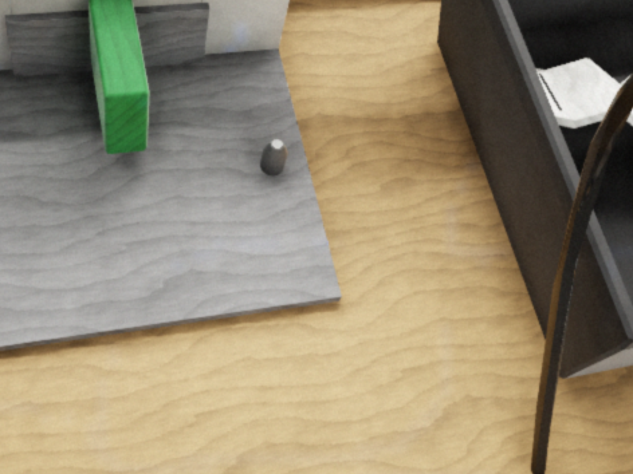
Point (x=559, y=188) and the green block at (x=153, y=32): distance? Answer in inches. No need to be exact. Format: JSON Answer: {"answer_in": 5}
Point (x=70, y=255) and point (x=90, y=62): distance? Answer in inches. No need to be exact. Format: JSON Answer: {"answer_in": 3}
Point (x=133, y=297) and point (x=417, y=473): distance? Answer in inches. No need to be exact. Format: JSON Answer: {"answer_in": 4}
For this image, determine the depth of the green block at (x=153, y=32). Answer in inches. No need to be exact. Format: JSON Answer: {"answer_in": 12}
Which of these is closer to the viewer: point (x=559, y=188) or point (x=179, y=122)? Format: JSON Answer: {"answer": "point (x=559, y=188)"}
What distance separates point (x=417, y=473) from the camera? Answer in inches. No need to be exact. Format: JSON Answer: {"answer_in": 11}
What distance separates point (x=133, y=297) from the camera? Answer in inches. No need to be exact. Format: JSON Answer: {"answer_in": 12}
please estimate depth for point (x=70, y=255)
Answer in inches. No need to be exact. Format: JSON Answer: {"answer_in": 12}
